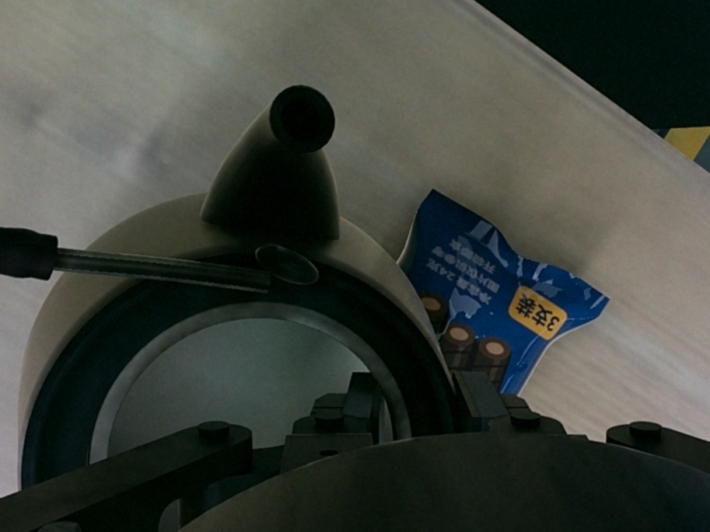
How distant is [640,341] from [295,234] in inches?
6.43

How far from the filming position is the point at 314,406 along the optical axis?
181 mm

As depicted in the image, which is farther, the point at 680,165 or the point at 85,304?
the point at 680,165

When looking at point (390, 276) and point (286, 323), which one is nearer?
point (390, 276)

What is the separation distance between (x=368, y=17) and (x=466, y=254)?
7.6cm

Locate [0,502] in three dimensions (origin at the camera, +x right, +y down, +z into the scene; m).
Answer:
(-0.045, 0.030, 0.119)

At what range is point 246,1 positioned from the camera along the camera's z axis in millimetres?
264

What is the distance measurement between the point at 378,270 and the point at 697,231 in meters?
0.157

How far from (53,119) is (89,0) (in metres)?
0.034

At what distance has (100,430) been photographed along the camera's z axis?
0.164 m

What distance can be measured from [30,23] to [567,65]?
38.3 cm

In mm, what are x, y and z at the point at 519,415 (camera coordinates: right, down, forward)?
(27, 24, 151)

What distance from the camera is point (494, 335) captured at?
0.261 m

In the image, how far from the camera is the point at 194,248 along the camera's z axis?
0.167 metres

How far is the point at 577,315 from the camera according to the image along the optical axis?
0.876 ft

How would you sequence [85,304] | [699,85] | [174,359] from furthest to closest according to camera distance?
[699,85] → [174,359] → [85,304]

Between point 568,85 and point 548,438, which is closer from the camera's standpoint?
point 548,438

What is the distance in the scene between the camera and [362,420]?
0.503ft

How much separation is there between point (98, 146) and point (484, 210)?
11.6cm

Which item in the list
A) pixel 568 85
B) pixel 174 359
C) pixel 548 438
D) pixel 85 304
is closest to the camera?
pixel 548 438

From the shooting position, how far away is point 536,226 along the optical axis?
0.288 m

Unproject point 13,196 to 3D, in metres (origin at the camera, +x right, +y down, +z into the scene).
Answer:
(-0.095, -0.019, 0.259)

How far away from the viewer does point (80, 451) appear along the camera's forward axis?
0.165m
